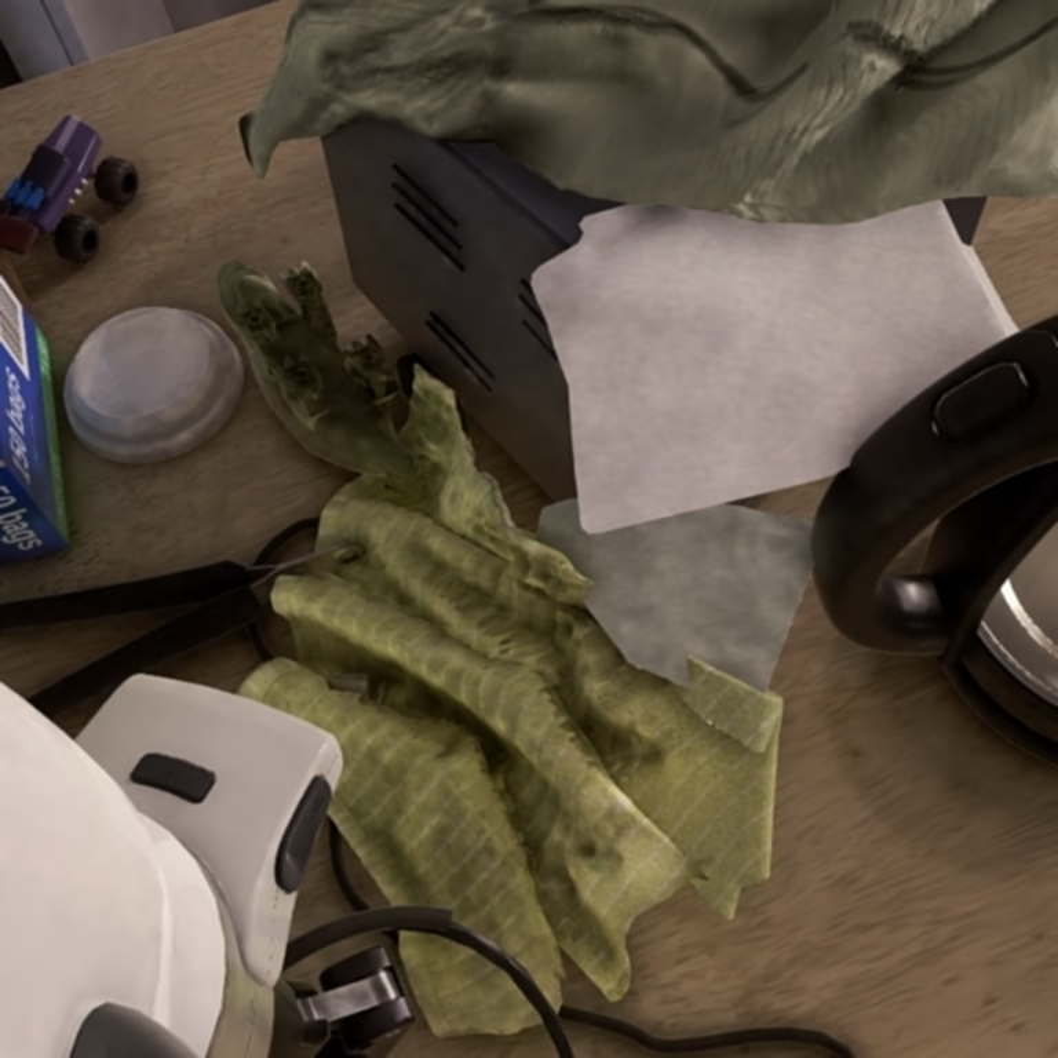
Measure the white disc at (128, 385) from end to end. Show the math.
True size ≈ 9.0 cm
Endpoints: (65, 385), (242, 385)
Size in pixels = 242 − 65 = 177 px
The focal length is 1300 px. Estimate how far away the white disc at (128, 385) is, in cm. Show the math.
Distance from the camera = focal length × true size / size in pixels = 1300 × 9.0 / 177 = 66.1 cm
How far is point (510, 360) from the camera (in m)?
0.529
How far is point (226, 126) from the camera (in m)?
0.764
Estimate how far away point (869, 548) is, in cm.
44.0
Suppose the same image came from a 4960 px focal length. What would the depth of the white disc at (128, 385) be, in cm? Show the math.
Distance from the camera = focal length × true size / size in pixels = 4960 × 9.0 / 177 = 252.2 cm
